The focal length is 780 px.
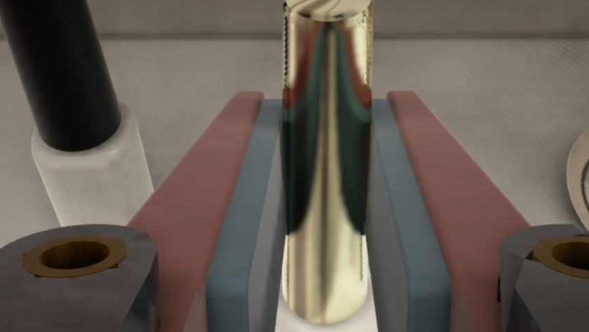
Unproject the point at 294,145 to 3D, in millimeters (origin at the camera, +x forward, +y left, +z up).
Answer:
(98, 0, 3)

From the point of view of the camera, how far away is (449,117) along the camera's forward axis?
22.0cm

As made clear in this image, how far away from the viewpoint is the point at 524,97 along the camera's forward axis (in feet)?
0.738

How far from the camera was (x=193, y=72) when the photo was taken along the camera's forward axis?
23.6cm

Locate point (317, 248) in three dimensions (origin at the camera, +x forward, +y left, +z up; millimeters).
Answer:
(110, -3, -12)

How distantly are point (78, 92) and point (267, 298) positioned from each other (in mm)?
84

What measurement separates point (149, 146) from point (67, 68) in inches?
3.00

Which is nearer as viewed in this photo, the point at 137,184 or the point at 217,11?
the point at 137,184

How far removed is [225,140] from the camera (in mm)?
87

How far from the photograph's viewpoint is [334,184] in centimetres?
10.0

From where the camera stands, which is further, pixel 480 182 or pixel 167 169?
pixel 167 169

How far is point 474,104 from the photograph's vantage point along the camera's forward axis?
0.734ft

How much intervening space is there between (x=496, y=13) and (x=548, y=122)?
0.041 metres

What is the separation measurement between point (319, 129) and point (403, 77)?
5.65 inches

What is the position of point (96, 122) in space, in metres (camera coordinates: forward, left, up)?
(0.152, 0.038, 0.008)

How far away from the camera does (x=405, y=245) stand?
61mm

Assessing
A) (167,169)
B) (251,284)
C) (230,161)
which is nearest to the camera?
(251,284)

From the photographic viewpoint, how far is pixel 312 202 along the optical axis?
0.103 metres

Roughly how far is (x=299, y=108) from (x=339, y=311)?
0.041 meters

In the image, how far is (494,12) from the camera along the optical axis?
0.239 meters

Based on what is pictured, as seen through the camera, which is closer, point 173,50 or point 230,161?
point 230,161

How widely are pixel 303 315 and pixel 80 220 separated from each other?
66mm

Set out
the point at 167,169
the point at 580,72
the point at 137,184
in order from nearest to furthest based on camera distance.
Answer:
the point at 137,184
the point at 167,169
the point at 580,72
